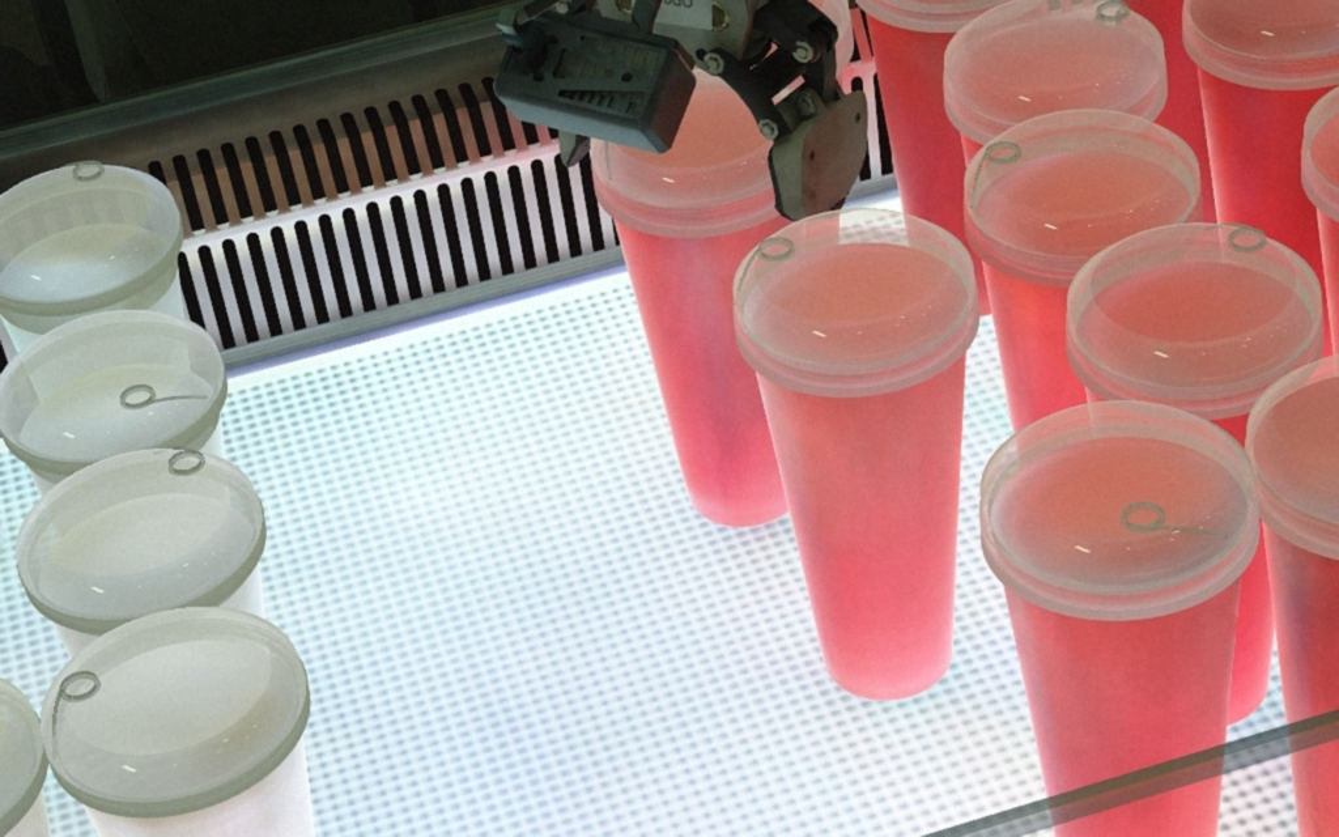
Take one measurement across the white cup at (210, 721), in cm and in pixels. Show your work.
Actual size ≈ 9.0 cm
Endpoints: (40, 721), (307, 721)
Apparent size = 307 − 40 = 267 px
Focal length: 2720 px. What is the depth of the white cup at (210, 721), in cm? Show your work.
Distance = focal length × actual size ÷ apparent size = 2720 × 9.0 ÷ 267 = 91.7 cm
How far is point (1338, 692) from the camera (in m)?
0.93
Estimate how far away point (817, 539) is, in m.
1.05
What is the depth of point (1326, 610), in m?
0.91
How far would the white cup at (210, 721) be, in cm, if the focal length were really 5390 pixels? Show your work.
Distance = focal length × actual size ÷ apparent size = 5390 × 9.0 ÷ 267 = 181.7 cm
